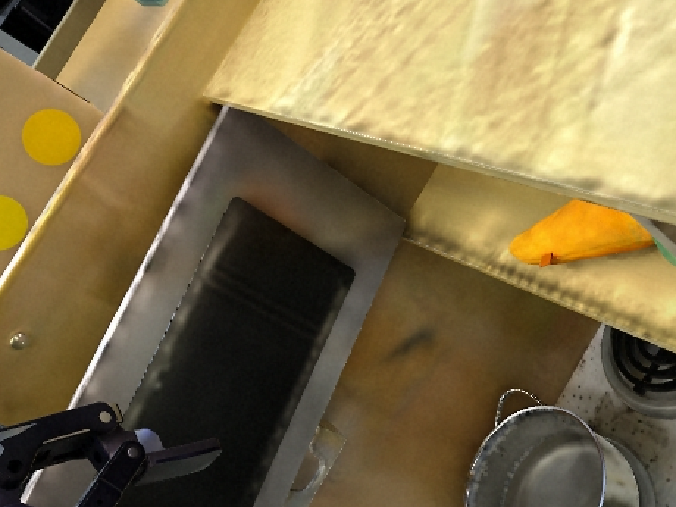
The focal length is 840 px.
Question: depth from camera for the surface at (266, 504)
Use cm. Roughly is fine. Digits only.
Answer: 54

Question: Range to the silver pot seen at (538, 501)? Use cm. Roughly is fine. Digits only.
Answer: 68

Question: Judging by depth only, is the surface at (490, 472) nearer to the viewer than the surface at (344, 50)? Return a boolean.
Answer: False

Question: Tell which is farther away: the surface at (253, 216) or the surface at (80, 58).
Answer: surface at (80, 58)

